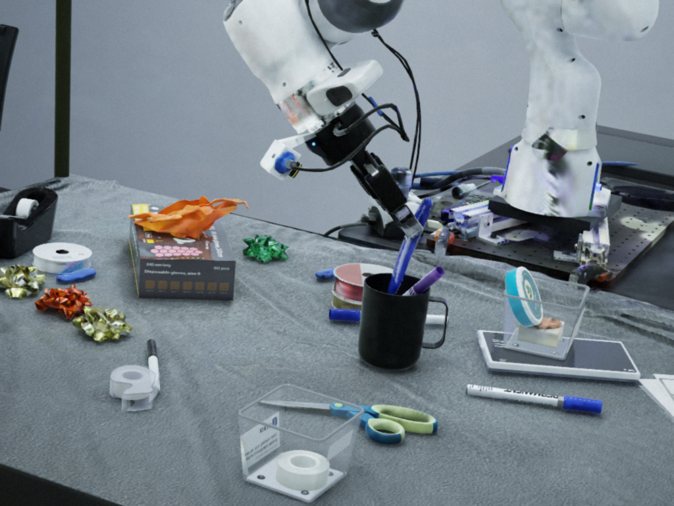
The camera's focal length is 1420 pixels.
Is the clear container near <275, 426> further away from the camera than the black mug near <394, 328>? (Y/N)
Answer: N.
Compared with the spot at pixel <528, 48>, is the spot at pixel <133, 344> farther from the camera? (Y/N)
Answer: N.
Find the depth of the blue marker near <517, 397>.
Answer: 170 centimeters.
which of the spot at pixel <393, 107> and the spot at pixel <617, 180> does the camera see from farther away
Answer: The spot at pixel <617, 180>.
